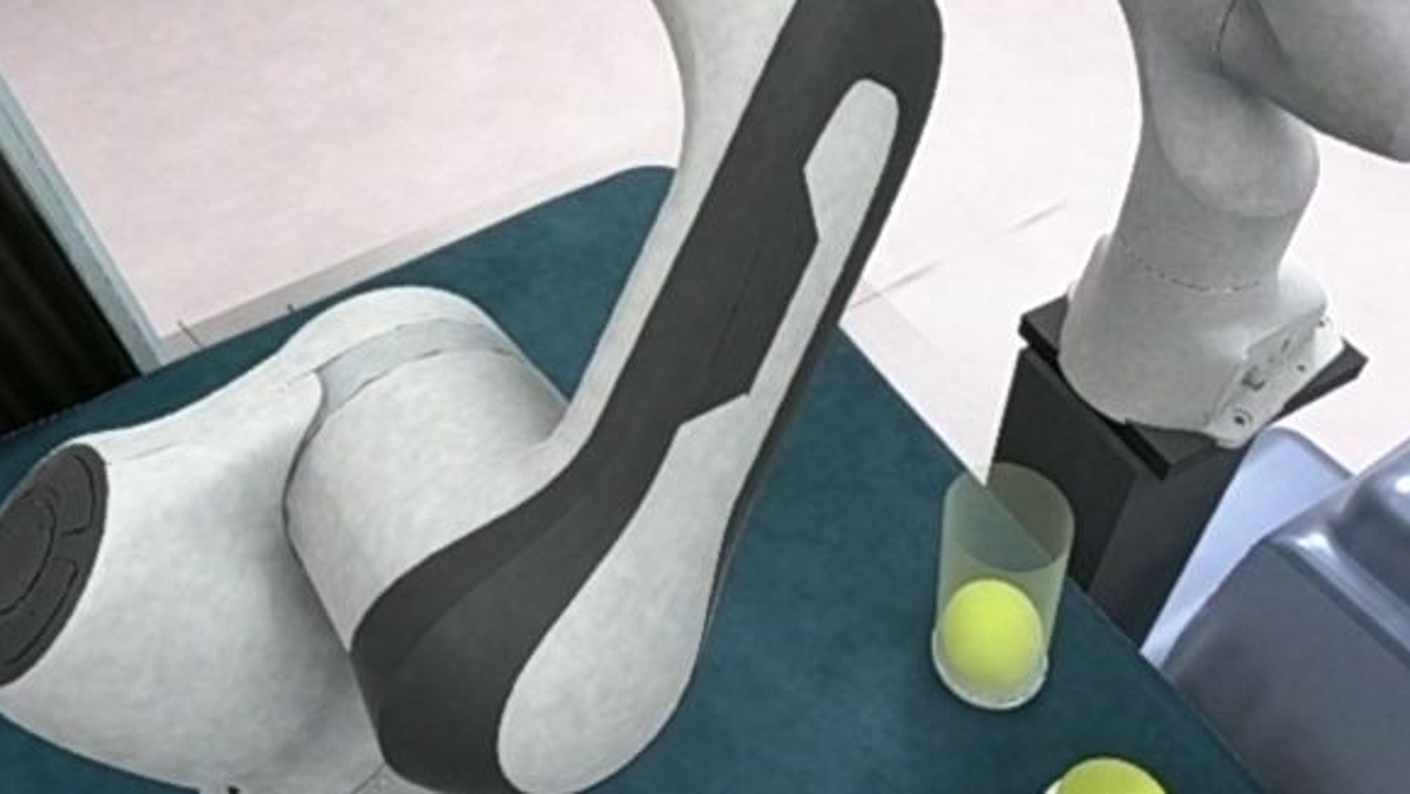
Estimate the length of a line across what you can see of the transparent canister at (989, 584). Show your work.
Actual span ≈ 6.8 cm
Endpoints: (940, 580), (1061, 591)
Apparent span = sqrt((1061 - 940)^2 + (591 - 580)^2) = 121 px
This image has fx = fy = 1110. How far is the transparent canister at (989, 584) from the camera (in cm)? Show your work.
Distance from the camera = focal length * actual span / apparent span = 1110 * 6.8 / 121 = 62.4 cm
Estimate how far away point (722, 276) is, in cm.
27.7
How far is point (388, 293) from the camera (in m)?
0.374
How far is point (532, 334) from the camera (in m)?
0.959
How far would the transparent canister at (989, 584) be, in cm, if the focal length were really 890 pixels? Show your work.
Distance from the camera = focal length * actual span / apparent span = 890 * 6.8 / 121 = 50.0 cm
